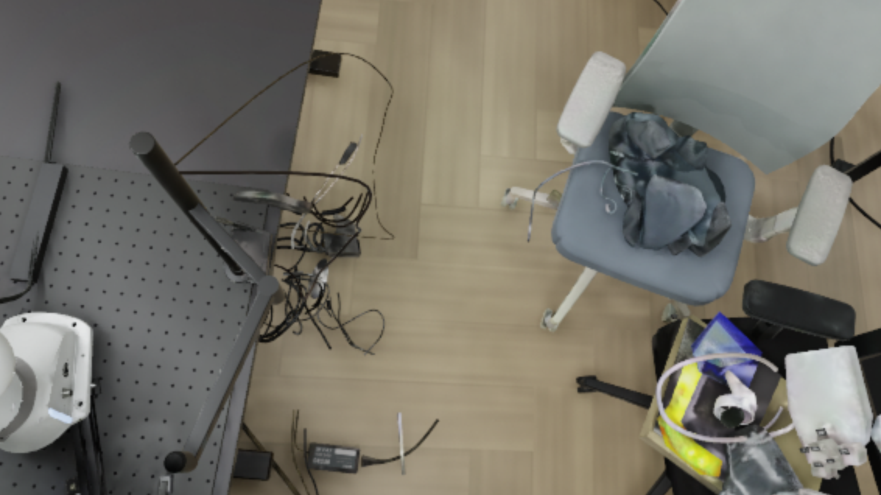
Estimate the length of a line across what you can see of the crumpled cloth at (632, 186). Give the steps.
Actual span ≈ 32.5 cm
Edge pixels: (628, 244), (639, 112)
Apparent span = √((639 - 628)² + (244 - 112)²) = 132 px
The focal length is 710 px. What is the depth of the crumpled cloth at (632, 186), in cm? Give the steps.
Distance = focal length · actual span / apparent span = 710 · 32.5 / 132 = 174.8 cm
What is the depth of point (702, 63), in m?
1.68
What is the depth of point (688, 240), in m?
1.69
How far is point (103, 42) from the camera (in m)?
1.41
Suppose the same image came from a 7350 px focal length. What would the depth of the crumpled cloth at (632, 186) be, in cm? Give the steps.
Distance = focal length · actual span / apparent span = 7350 · 32.5 / 132 = 1809.7 cm
